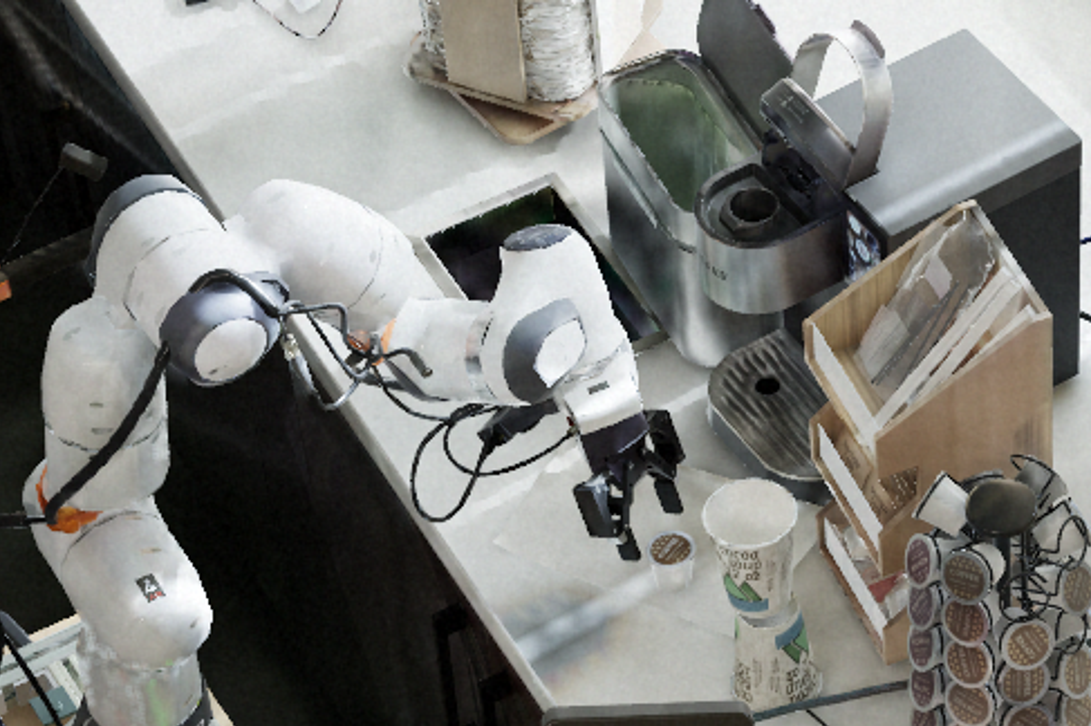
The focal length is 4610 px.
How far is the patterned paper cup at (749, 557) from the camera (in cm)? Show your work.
True size ≈ 13.2 cm
Endpoints: (749, 479), (749, 617)
Size in pixels = 617 − 479 = 138 px
Depth = focal length × true size / size in pixels = 4610 × 13.2 / 138 = 441.0 cm
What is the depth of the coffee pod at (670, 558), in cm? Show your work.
True size ≈ 6.1 cm
Endpoints: (670, 531), (670, 593)
Size in pixels = 593 − 531 = 62 px
Depth = focal length × true size / size in pixels = 4610 × 6.1 / 62 = 453.6 cm
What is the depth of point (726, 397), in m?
4.642
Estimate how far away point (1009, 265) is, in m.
4.215
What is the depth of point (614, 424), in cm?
439.3
